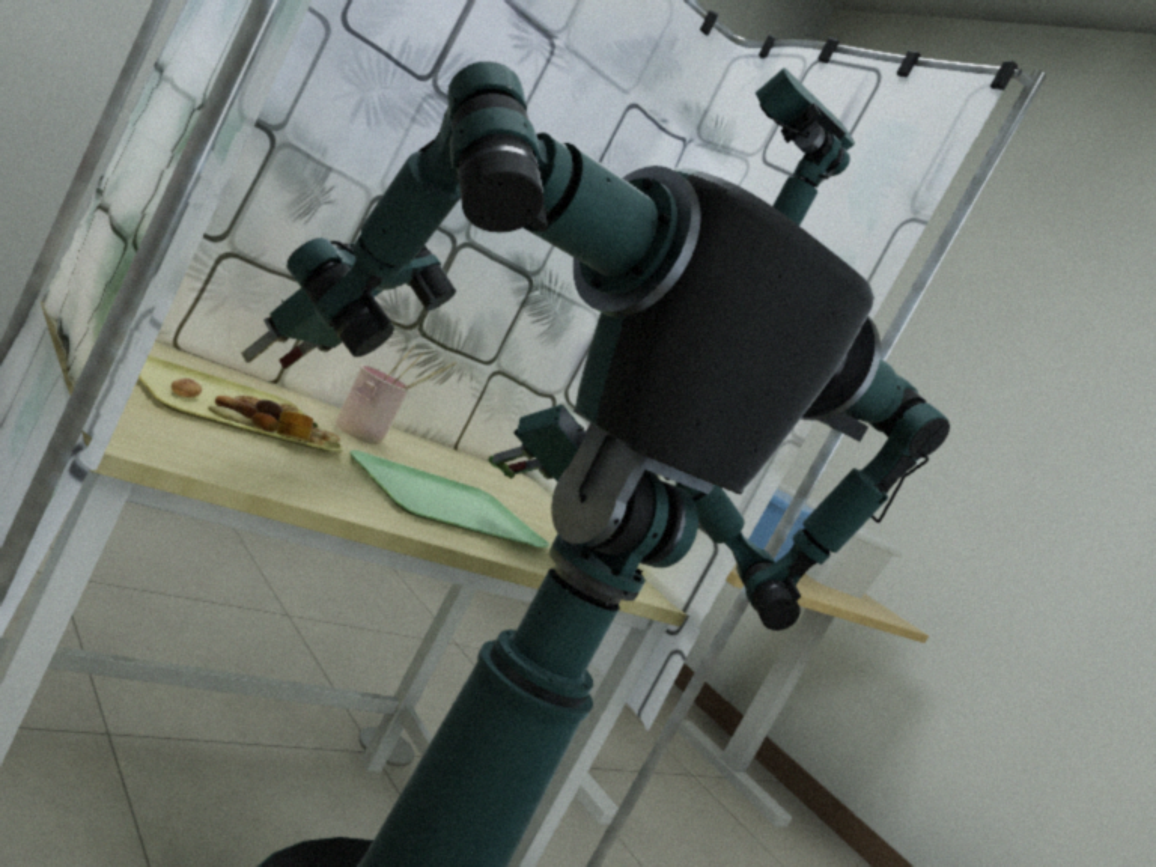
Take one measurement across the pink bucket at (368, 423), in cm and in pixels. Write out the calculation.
Actual size ≈ 9.1 cm
Opposite edges: (347, 394), (395, 418)
Size in the image = √((395 - 347)² + (418 - 394)²) = 54 px
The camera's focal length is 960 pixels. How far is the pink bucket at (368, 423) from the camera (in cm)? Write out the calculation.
Depth = focal length · actual size / size in the image = 960 · 9.1 / 54 = 161.8 cm
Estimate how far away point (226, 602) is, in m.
2.533
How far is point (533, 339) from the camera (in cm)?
198.4
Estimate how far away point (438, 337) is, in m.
1.863
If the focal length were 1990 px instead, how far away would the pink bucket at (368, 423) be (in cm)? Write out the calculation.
Depth = focal length · actual size / size in the image = 1990 · 9.1 / 54 = 335.4 cm
